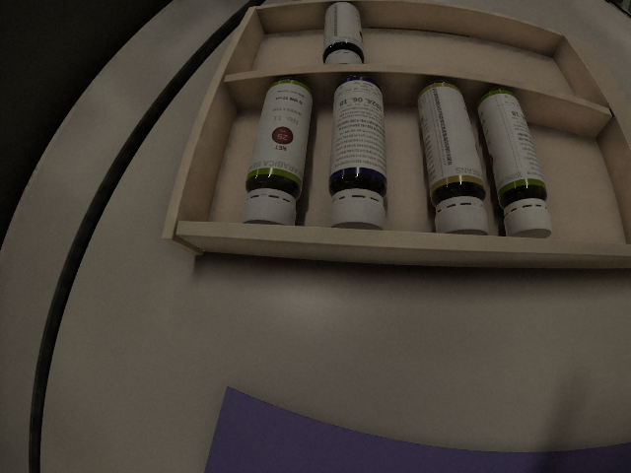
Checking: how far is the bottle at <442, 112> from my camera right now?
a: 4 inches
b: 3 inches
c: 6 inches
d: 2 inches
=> a
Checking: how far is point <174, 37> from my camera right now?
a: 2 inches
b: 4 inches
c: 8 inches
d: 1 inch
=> c
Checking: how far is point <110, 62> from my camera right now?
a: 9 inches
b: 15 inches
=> a
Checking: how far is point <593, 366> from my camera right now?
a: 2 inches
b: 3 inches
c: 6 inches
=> b
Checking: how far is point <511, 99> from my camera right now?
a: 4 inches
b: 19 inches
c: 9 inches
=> a
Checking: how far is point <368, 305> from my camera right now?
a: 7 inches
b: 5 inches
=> b
